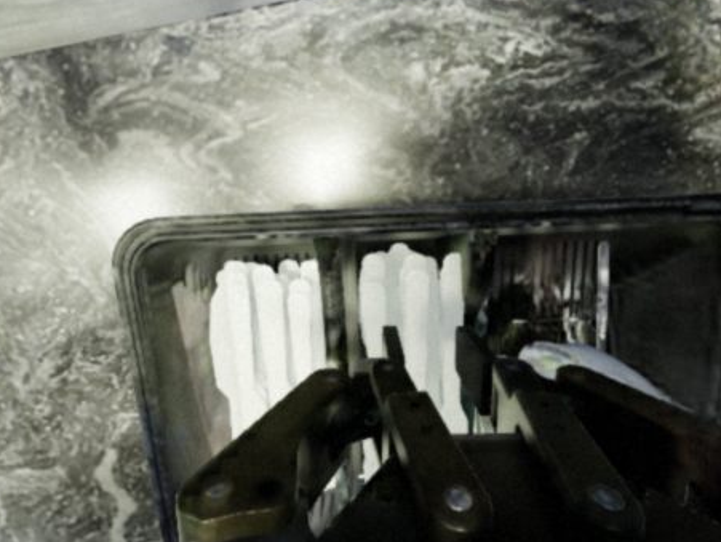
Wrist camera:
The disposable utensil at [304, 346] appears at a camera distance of 0.217 meters.
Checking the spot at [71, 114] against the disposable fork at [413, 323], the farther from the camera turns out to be the spot at [71, 114].
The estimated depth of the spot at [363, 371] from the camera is 0.128 meters.
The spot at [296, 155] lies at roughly 0.231 meters from the camera.
